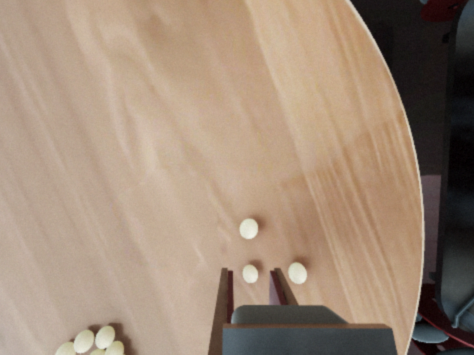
Operator: Between the cream rounded ball at x=294, y=269 and the point at x=472, y=107, which sits closer to the tool tip? Tell me briefly.
Robot: It's the cream rounded ball at x=294, y=269 that's closer.
Operator: lateral delta fingertips to the point at x=459, y=169
[cm] Tell me briefly.
Robot: Around 33.0 cm to the right.
Operator: Which way, and how far, should the hand shift sideways to be centered on the point at x=463, y=37? [cm] Tell me briefly.
Robot: Estimate: 31.6 cm to the right.
Operator: Report the point at x=463, y=37's offset above or below the gripper's aim line in the gripper's own frame. [cm] Tell me briefly.
Robot: About 23.4 cm up.
